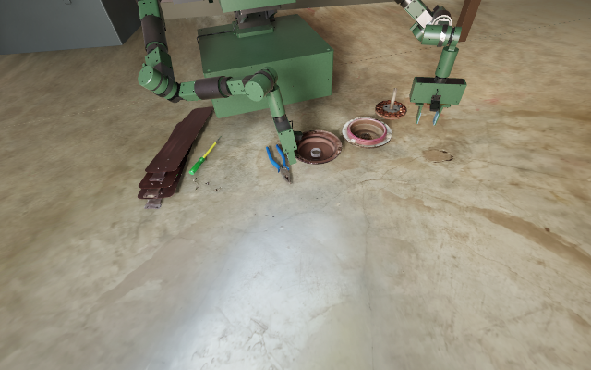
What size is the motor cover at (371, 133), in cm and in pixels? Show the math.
True span ≈ 19.3 cm
Edges: (341, 133), (392, 133)
Span in pixels = 392 - 341 = 51 px
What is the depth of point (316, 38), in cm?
116.9
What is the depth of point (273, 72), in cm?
72.9
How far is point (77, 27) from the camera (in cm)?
185.0
